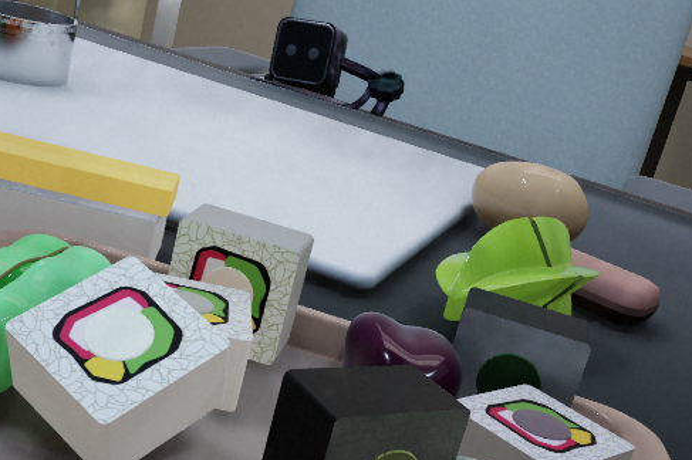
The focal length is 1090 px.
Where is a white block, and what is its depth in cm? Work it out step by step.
Pixel: (131, 386)
Edges: (40, 413), (193, 309)
Span in the image = √((193 − 40)² + (413 − 309)²) = 185 px
True span ≈ 4.3 cm
Distance = focal length × true span / span in the image = 1090 × 4.3 / 185 = 25.3 cm
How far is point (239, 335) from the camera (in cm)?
28.7
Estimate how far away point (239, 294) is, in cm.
31.6
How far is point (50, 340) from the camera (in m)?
0.245
